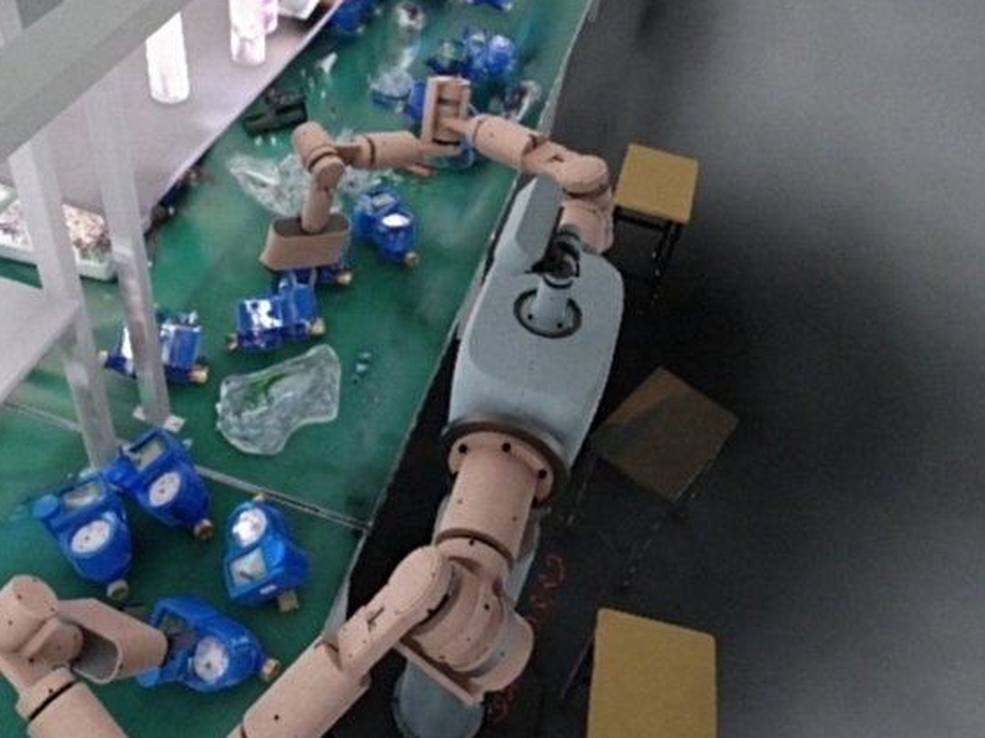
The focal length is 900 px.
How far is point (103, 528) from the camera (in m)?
1.389
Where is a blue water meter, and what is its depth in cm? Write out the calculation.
Pixel: (80, 525)
Edges: (64, 485), (128, 570)
Span in pixels = √((128 - 64)² + (570 - 485)²) = 106 px
True span ≈ 16.7 cm
Distance from the camera = focal length · true span / span in pixels = 900 · 16.7 / 106 = 141.8 cm
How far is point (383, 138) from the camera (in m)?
1.612
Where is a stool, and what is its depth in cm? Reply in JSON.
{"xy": [650, 707], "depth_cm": 170.3}
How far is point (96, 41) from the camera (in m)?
0.702
